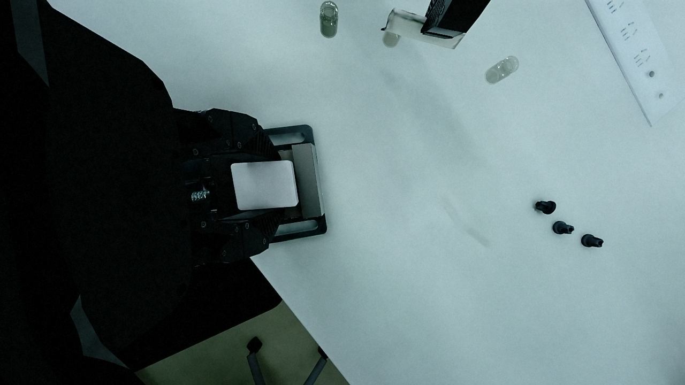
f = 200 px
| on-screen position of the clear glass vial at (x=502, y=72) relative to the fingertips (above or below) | above |
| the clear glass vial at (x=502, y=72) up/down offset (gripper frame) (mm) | up 137 |
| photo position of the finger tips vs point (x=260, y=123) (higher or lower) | lower |
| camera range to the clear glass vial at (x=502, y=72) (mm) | 248 |
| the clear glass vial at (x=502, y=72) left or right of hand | right |
